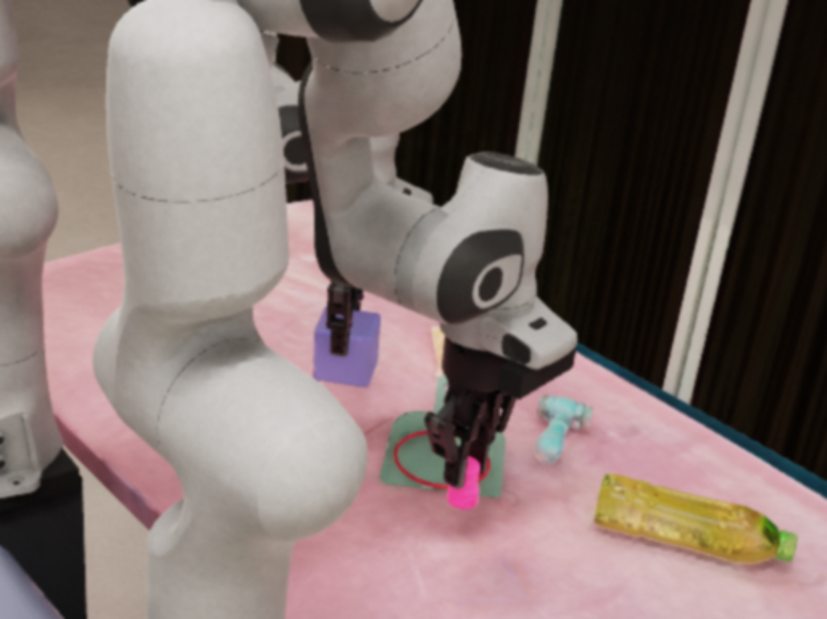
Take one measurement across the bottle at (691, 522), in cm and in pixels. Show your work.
Actual size: about 19.3 cm
Edge pixels: (598, 499), (780, 544)
Size in the image = sqrt((780 - 598)^2 + (544 - 499)^2) = 187 px
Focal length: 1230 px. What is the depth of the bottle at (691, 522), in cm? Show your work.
Distance from the camera = focal length * actual size / size in the image = 1230 * 19.3 / 187 = 126.9 cm
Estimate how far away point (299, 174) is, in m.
1.296
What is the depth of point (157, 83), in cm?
70.8
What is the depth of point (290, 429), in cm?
78.8
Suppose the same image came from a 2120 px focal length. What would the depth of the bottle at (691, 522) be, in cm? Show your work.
Distance from the camera = focal length * actual size / size in the image = 2120 * 19.3 / 187 = 218.8 cm
